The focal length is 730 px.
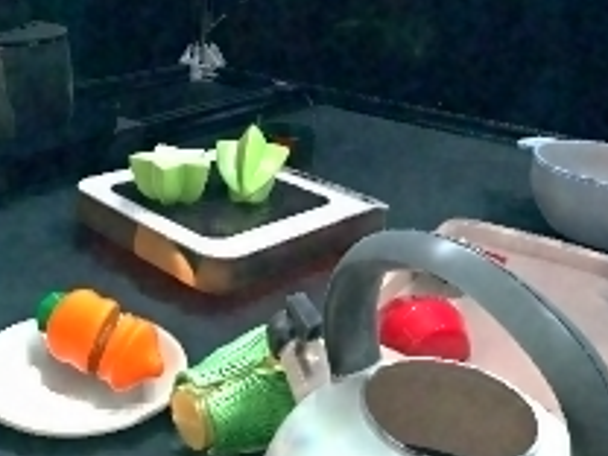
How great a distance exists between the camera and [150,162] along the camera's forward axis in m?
0.452

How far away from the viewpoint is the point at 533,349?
0.201 metres

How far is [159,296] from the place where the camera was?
1.399 ft

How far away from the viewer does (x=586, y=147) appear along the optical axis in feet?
2.044

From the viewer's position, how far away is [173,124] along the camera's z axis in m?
0.726

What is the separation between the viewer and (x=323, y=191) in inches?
20.33

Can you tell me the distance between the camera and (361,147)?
0.748 m

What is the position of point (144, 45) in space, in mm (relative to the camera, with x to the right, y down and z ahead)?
(-211, -239, 919)

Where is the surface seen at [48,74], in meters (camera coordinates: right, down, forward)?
(-0.203, -0.122, 0.550)

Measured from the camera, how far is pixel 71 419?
0.310m

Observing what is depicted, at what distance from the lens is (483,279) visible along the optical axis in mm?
213

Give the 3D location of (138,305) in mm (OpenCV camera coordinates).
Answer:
(-97, 43, 415)
